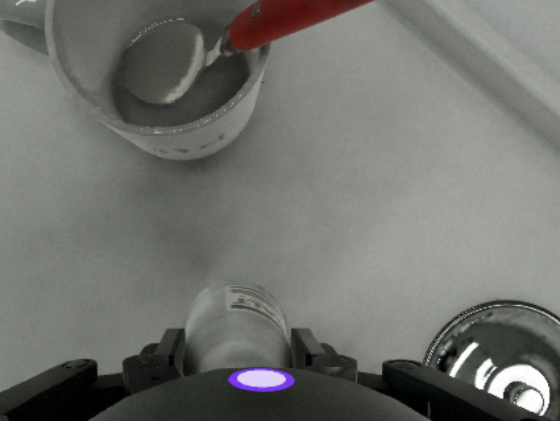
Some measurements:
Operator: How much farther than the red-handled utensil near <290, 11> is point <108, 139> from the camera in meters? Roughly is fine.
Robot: Roughly 0.12 metres.
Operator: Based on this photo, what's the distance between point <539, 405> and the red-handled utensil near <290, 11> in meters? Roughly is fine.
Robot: Roughly 0.24 metres.
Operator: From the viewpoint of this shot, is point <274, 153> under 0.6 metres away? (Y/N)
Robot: Y.
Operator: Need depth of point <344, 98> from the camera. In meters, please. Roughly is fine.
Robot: Roughly 0.28 metres.
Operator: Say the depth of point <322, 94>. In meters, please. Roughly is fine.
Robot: Roughly 0.28 metres.
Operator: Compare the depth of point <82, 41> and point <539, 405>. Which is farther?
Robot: Point <539, 405>.
